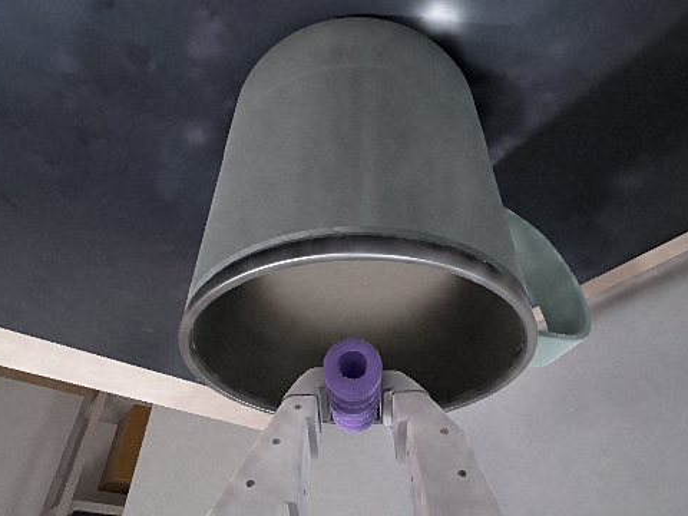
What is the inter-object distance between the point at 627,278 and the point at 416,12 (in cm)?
18.7

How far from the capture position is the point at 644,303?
234 mm

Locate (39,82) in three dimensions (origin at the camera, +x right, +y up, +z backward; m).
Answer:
(-0.105, 0.061, -0.161)

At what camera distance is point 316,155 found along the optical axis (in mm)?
101

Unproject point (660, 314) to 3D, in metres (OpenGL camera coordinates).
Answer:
(0.155, -0.028, -0.226)

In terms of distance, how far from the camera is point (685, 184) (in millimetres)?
194

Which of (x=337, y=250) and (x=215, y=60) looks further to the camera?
(x=215, y=60)

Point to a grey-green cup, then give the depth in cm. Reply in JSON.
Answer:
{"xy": [371, 234], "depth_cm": 8.7}

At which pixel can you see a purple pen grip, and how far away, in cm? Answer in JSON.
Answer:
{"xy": [360, 370], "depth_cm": 11.0}

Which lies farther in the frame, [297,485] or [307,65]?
[307,65]

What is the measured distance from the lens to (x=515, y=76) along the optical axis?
15.7 centimetres

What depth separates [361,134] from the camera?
0.104 metres

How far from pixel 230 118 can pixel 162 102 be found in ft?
0.078

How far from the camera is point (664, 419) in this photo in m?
0.207

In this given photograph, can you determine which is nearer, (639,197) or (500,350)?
(500,350)

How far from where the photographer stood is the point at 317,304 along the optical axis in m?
0.169

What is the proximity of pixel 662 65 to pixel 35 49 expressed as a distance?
0.207 meters

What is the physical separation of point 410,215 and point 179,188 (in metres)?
0.139

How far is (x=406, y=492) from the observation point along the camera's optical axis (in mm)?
309
